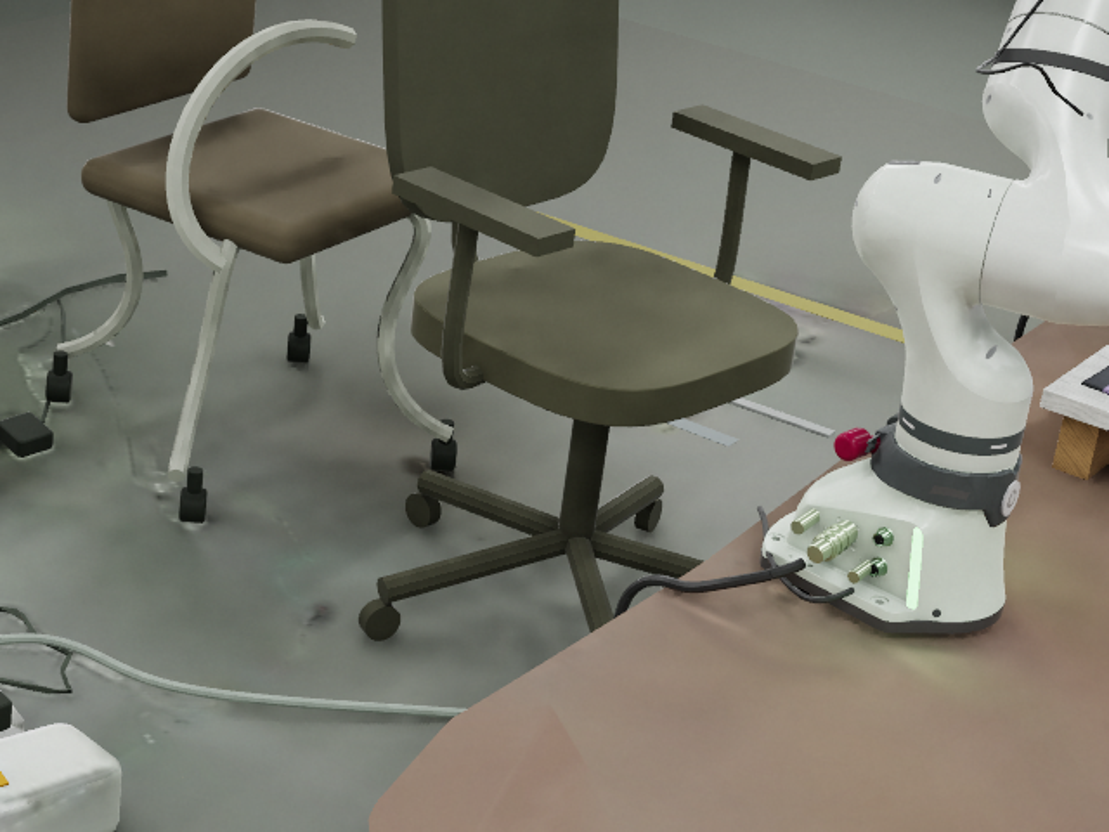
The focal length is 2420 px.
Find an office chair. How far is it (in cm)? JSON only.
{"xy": [595, 314], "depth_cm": 339.5}
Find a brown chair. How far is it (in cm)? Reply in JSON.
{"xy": [276, 162], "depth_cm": 381.1}
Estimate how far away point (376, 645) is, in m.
3.443
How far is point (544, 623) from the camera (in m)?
3.562
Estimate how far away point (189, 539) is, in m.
3.659
